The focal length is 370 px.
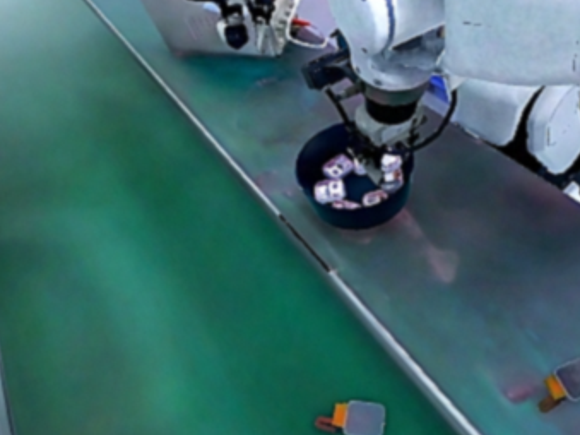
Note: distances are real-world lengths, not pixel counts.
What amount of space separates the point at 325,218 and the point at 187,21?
0.606m

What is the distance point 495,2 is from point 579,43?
0.052 m

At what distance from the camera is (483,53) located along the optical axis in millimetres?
211

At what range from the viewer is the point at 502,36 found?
0.194m

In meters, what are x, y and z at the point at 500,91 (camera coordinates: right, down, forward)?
(0.351, -0.205, 0.537)

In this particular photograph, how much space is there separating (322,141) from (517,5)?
1.434ft

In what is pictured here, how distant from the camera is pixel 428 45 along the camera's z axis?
28.4cm

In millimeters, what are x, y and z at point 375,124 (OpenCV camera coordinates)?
(97, -98, 380)

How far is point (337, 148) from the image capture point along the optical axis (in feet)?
2.068

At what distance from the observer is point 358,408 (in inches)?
17.02

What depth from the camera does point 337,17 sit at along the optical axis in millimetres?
279

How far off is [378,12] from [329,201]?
0.370m

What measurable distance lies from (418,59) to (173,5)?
0.746m

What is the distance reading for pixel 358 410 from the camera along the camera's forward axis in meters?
0.431

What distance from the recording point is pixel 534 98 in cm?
55.0

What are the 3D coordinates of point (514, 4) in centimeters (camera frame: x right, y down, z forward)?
(12.6, -11.8, 17.7)

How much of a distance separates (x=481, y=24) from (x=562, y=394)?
1.308ft

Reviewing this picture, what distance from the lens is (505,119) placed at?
0.576m
